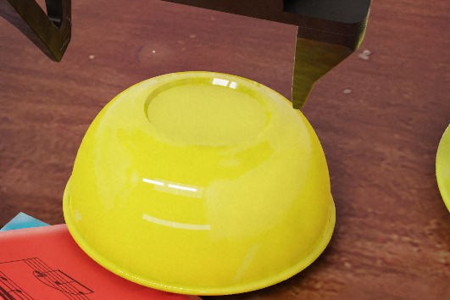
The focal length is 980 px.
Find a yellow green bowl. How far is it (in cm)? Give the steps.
Position in the image: (203, 155)
Endpoints: (67, 183), (329, 183)
Size in the image = 329 - 67 = 262 px
True size ~ 10.6 cm
Distance = focal length * true size / size in the image = 980 * 10.6 / 262 = 39.6 cm
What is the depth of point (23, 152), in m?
0.46
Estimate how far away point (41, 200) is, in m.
0.43
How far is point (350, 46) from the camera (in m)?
0.30
